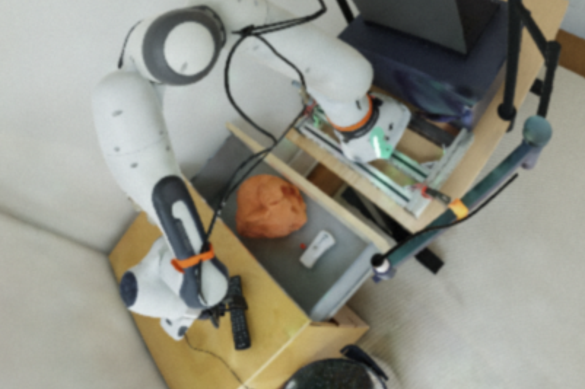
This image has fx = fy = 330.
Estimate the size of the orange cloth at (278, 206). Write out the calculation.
Physical size: about 24.0 cm
Opposite edges: (237, 206), (306, 206)
Apparent size = 306 - 237 = 69 px
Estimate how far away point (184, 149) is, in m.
1.320
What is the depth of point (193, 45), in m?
0.366
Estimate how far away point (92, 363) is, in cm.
71.5
